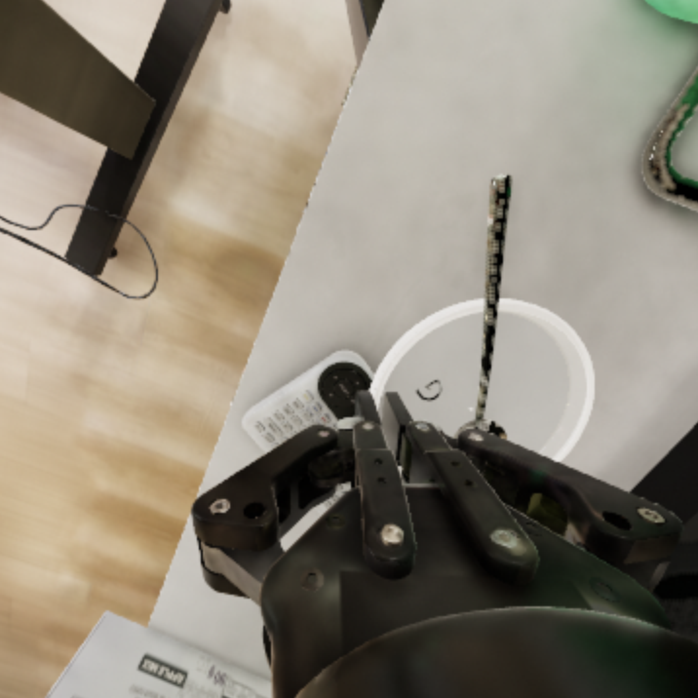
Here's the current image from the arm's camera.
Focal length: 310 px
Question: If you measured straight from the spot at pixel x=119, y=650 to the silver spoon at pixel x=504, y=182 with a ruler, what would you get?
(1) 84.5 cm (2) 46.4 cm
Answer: 2

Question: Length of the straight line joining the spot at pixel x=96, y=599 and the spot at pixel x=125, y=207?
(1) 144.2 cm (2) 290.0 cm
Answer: 1

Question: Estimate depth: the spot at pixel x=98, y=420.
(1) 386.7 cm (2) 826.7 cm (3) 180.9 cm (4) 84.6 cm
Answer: 4

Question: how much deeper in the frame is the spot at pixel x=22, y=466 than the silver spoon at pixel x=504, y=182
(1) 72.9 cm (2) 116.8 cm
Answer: 1

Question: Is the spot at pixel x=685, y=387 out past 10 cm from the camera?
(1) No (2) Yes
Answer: 2

